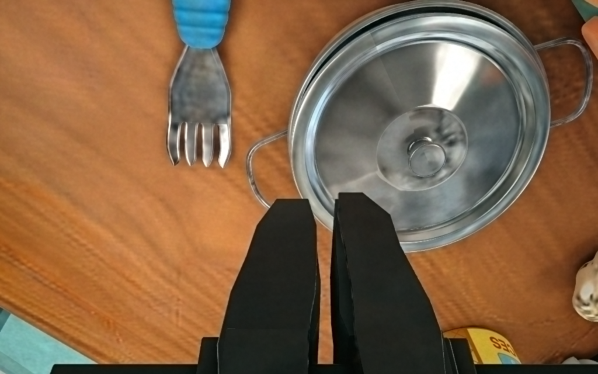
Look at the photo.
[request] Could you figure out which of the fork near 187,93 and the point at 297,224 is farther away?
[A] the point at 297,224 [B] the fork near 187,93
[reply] B
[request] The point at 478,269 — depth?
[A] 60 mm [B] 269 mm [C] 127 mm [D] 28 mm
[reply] B
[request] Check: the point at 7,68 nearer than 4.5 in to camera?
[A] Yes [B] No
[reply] B
